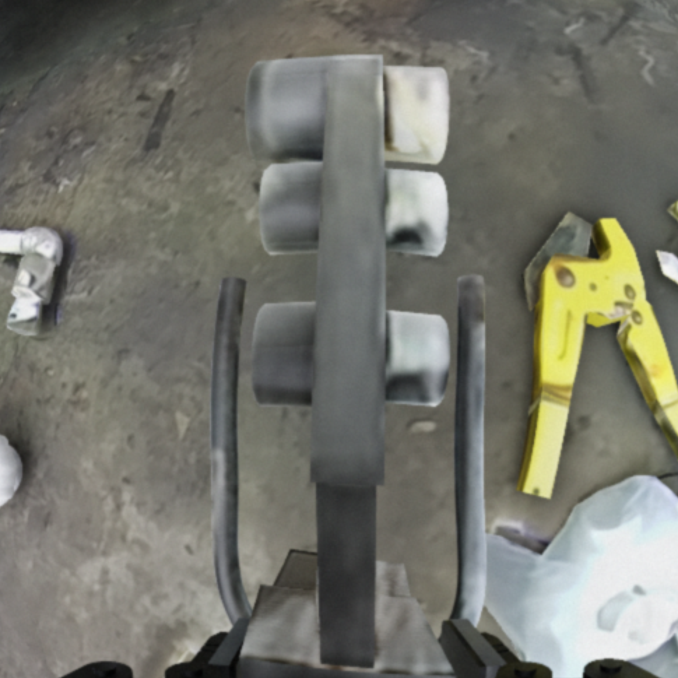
[INFO] the yellow pipe cutter seen at [562, 299] depth (centimetres): 31.4
[INFO] closest between the point at [213, 646] and the thin pipe seen at [32, 277]: point at [213, 646]
[INFO] camera depth of the grey pipe welding heater seen at [313, 127] (centimetres): 12.7
[INFO] the point at [347, 666] depth (centimetres): 8.6
[INFO] farthest of the point at [389, 372] and the point at [554, 248]: point at [554, 248]
[INFO] the point at [469, 369] z-depth (centimetres): 19.8
